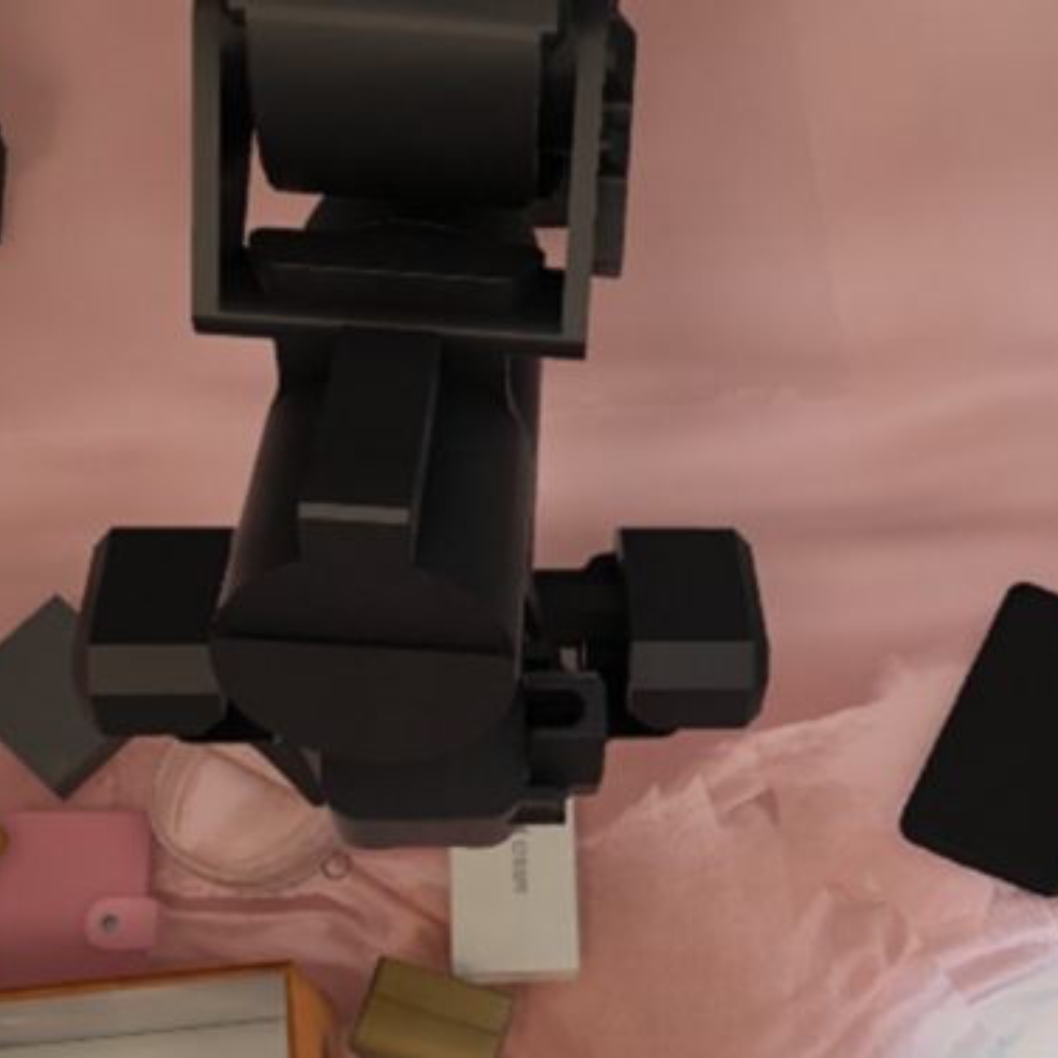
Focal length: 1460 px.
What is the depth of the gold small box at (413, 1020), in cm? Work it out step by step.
True size ~ 6.0 cm
Endpoints: (363, 1005), (503, 1048)
Size in pixels = sqrt((503 - 363)**2 + (1048 - 1005)**2) = 146 px
Depth = focal length * true size / size in pixels = 1460 * 6.0 / 146 = 60.0 cm
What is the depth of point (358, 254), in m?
0.28
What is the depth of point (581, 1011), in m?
0.65
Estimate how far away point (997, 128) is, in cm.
78.6
